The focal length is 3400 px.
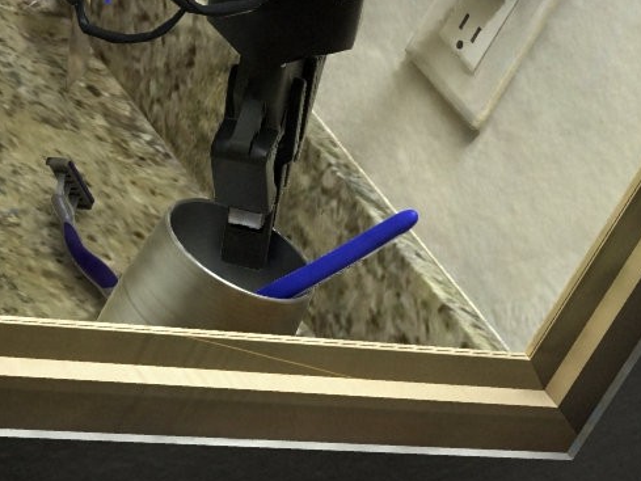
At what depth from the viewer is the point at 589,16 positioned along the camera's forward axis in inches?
66.76

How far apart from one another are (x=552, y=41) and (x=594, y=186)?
8.1cm

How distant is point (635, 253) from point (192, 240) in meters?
0.221

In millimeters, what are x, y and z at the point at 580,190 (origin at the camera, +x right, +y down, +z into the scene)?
(129, -25, 1692)

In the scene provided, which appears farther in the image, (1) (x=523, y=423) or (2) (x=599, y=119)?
(2) (x=599, y=119)

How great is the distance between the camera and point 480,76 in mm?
1740

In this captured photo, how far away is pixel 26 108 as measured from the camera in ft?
6.097

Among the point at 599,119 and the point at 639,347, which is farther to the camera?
the point at 599,119

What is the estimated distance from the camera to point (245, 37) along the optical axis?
5.064 ft

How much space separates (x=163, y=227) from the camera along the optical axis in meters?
1.580

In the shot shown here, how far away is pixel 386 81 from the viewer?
1803mm

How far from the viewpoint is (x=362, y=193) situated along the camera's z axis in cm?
179.1

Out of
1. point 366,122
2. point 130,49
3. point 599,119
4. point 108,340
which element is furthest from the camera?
point 130,49

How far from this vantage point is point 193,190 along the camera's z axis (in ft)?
6.146

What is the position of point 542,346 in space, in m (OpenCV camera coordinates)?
(0.102, 0.049, 1.559)

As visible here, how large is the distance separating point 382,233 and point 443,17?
0.236 metres

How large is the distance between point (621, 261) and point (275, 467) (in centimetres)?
19.1

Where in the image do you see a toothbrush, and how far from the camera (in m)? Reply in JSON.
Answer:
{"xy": [405, 220], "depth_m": 1.553}
